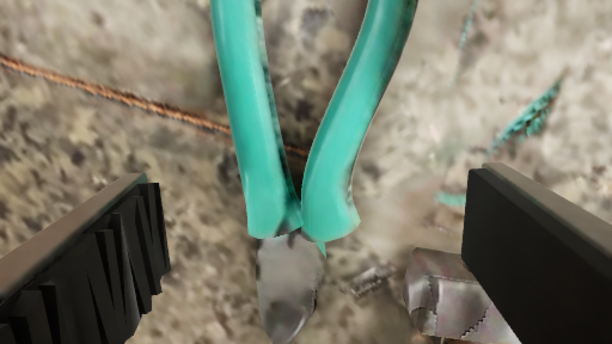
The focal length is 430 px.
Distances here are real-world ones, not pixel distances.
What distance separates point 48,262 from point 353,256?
0.359 ft

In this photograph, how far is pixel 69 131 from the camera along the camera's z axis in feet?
0.44

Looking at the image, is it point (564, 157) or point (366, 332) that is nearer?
point (564, 157)

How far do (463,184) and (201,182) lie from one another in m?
0.09

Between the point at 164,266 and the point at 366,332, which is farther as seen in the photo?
the point at 366,332

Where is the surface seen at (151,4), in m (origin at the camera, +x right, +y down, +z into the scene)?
(-0.045, -0.049, 0.124)

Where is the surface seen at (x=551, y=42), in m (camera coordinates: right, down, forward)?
(0.073, -0.038, 0.127)

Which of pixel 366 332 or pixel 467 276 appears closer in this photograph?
pixel 467 276

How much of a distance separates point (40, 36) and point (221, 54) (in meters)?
0.06

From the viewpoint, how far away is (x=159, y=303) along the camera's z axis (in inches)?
6.07

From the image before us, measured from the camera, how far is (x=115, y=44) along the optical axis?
0.418 ft

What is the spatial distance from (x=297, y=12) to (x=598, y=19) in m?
0.09

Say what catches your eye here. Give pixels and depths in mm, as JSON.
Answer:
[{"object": "green handled pliers", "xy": [285, 315], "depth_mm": 142}]

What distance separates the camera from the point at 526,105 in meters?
0.13

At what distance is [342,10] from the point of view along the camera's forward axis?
0.12 metres

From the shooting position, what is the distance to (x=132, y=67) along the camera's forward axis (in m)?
0.13

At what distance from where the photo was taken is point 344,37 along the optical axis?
12.6 cm

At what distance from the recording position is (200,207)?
0.469ft
